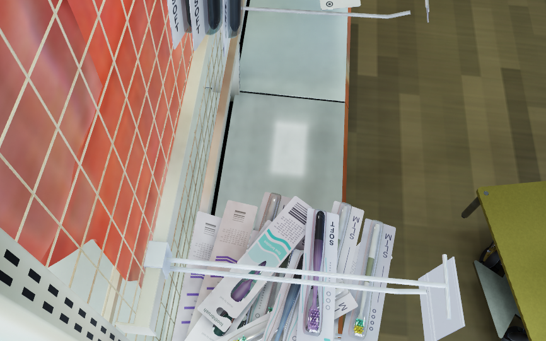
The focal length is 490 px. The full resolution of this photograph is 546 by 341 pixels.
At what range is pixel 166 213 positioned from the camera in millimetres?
485

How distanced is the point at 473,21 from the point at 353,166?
83.9 centimetres

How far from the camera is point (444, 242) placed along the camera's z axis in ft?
4.908

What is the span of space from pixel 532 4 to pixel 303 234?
1.769m

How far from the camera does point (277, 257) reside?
29.06 inches

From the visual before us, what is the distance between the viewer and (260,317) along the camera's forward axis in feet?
2.314

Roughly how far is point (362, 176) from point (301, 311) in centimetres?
95.4

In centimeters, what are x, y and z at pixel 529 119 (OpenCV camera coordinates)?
(88.6, -17.6, 173.4)

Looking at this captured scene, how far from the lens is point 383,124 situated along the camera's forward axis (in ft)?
5.554

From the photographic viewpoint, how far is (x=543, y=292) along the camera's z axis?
45.41 inches

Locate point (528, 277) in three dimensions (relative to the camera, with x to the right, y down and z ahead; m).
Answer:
(0.594, 0.248, 1.169)

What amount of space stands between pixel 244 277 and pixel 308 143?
1.013 m

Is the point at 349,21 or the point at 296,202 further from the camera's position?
the point at 349,21

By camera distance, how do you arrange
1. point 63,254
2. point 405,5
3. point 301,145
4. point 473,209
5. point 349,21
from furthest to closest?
point 405,5
point 349,21
point 301,145
point 473,209
point 63,254

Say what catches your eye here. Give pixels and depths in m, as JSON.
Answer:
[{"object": "packet", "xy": [277, 243], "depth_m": 0.749}, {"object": "display hook label holder", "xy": [451, 316], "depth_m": 0.449}]

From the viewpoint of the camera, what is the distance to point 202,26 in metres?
0.438

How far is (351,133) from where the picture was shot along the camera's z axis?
166.8 cm

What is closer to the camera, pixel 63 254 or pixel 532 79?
pixel 63 254
